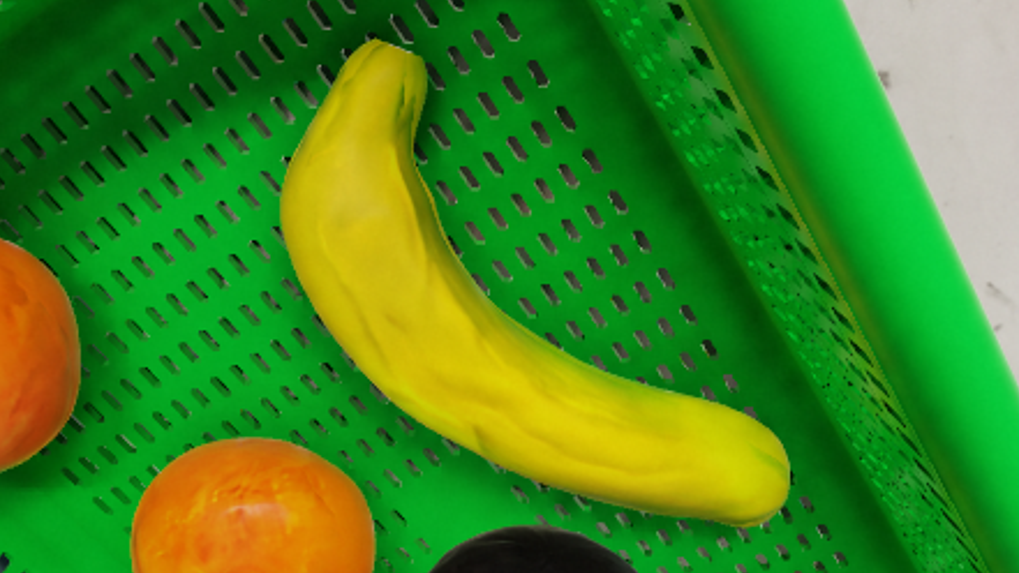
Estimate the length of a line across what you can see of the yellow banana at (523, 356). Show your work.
Real size ≈ 12.1 cm
Endpoints: (309, 127), (675, 517)
Size in the image = √((675 - 309)² + (517 - 127)²) = 535 px
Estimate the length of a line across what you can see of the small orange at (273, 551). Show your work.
Real size ≈ 5.9 cm
Endpoints: (129, 551), (374, 551)
Size in the image = 374 - 129 = 245 px
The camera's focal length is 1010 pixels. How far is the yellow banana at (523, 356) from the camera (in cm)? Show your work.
Depth = focal length × real size / size in the image = 1010 × 12.1 / 535 = 22.8 cm
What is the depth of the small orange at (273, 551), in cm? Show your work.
Depth = focal length × real size / size in the image = 1010 × 5.9 / 245 = 24.3 cm
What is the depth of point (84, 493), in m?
0.276
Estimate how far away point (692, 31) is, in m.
0.143
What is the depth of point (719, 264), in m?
0.247
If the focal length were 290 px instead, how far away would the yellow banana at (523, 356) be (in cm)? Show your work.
Depth = focal length × real size / size in the image = 290 × 12.1 / 535 = 6.6 cm
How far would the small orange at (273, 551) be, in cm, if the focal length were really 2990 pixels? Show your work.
Depth = focal length × real size / size in the image = 2990 × 5.9 / 245 = 72.0 cm
